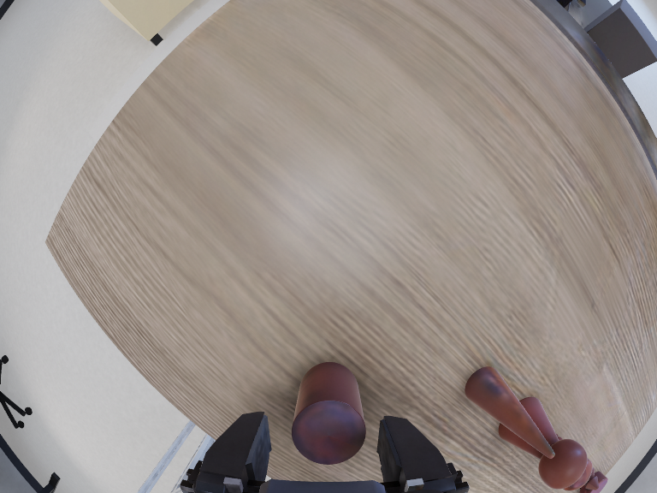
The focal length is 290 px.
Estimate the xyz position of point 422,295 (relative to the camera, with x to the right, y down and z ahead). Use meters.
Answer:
(0.050, 0.026, 0.147)

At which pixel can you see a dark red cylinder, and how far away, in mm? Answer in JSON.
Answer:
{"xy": [317, 437], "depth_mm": 111}

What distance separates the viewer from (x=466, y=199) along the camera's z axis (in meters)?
0.14

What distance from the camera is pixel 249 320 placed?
148 mm

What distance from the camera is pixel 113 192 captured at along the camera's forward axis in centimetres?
14.5

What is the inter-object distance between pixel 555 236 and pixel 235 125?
0.20 m

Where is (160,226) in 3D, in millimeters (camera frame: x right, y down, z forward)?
(-96, -11, 146)

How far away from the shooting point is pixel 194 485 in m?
0.06

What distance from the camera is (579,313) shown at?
14.7cm

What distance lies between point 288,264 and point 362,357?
0.210ft

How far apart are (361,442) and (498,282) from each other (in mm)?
114

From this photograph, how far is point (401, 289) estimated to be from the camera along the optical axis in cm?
14.7

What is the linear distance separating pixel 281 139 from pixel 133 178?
9.4cm

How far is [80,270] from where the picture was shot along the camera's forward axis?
147 mm

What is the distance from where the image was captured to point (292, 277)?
0.15m

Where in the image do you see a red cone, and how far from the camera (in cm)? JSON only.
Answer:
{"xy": [511, 416], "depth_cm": 10.6}
